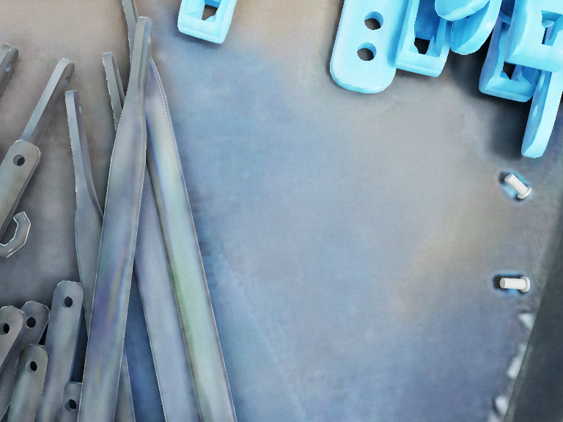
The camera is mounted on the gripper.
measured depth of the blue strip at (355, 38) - 114 mm
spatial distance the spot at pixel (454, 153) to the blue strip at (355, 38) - 28 mm
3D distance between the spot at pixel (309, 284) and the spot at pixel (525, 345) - 39 mm
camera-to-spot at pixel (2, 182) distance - 104 mm
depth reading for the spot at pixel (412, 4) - 111 mm
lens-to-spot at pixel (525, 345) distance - 111 mm
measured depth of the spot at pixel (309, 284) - 112 mm
